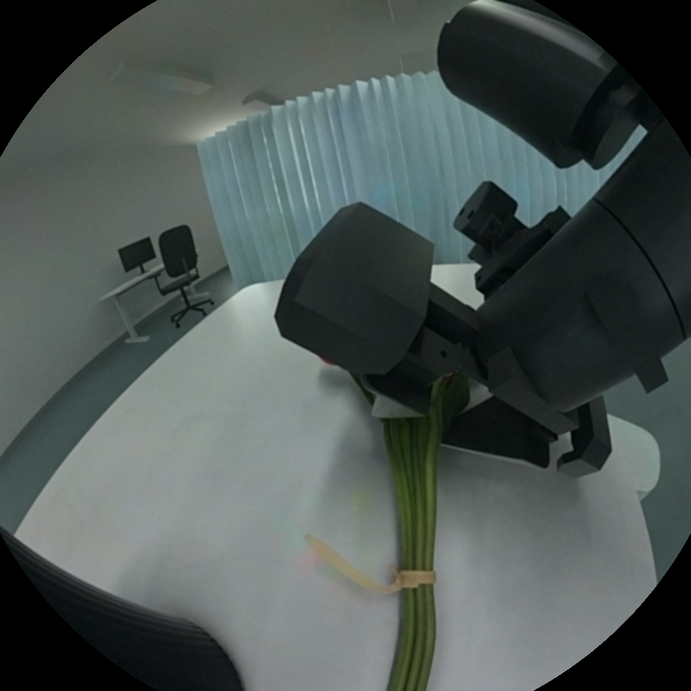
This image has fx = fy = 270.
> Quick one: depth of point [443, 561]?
about 10.9 cm
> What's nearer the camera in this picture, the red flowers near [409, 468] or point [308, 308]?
point [308, 308]
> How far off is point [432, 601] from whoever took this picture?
about 7.7 cm
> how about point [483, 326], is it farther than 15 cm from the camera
no
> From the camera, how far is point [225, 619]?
about 8.7 cm
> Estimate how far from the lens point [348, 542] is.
about 13.0 cm
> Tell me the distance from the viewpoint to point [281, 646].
about 7.5 cm
